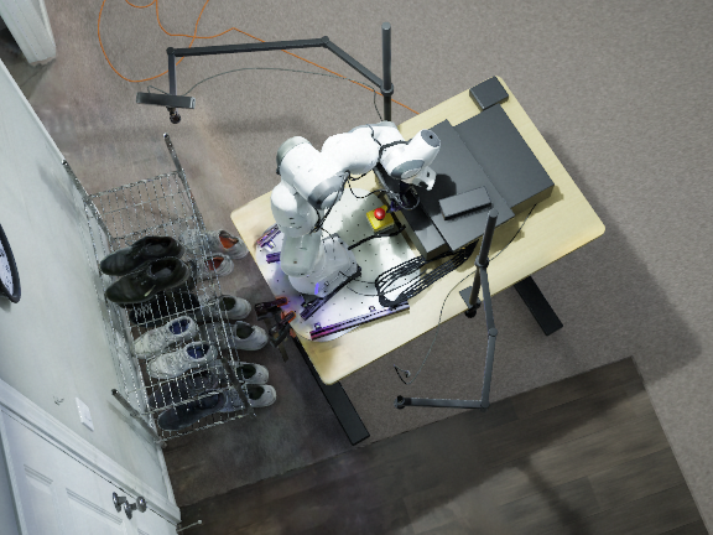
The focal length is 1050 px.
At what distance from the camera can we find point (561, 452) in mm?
4292

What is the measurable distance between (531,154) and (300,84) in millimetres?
1771

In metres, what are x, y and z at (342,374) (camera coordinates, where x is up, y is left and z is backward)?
(-0.339, 0.045, -3.327)

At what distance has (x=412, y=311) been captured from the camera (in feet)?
11.12

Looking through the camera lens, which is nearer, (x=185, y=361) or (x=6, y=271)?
(x=6, y=271)

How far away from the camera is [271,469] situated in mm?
4295

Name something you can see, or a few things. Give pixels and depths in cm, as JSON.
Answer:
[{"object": "small black box", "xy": [489, 87], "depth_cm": 360.8}, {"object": "black shoe", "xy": [170, 269], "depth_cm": 396.3}, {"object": "dark grey rectangular block", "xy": [480, 193], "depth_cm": 334.3}, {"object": "wire shelf rack", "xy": [173, 154], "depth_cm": 398.0}]

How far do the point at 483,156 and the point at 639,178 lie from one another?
1.52 meters

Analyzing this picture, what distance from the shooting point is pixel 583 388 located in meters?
4.38

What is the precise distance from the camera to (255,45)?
3269mm

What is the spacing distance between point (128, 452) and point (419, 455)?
4.084 feet

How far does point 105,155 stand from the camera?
483.1 cm

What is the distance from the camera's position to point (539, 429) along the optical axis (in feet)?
14.20

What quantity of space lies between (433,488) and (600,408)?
2.539 ft

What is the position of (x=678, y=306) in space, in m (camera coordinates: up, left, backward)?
(-0.167, -1.383, -4.490)

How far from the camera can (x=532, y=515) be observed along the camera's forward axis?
4205 millimetres

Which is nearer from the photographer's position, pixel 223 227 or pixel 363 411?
pixel 363 411

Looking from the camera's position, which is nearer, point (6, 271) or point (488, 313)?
point (6, 271)
